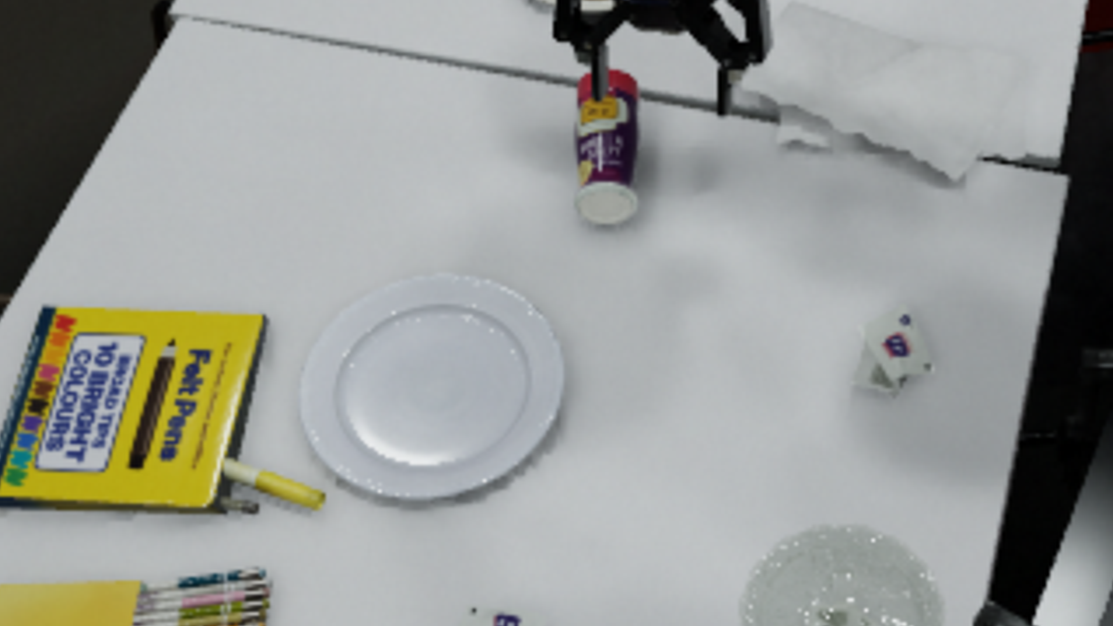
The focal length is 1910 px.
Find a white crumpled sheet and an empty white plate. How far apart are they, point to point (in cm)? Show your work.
White crumpled sheet: pixel (841, 96), depth ≈ 151.6 cm
Empty white plate: pixel (376, 396), depth ≈ 136.6 cm
Offset in the image plane ≈ 41.1 cm
Depth offset = 151.6 - 136.6 = 15.0 cm
Straight-line distance = sqrt(offset in the image plane^2 + depth offset^2) = sqrt(41.1^2 + 15.0^2) = 43.8 cm
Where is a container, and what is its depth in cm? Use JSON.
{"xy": [610, 173], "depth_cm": 143.1}
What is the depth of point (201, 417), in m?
1.340
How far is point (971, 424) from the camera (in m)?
1.342
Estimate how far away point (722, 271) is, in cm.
142.9
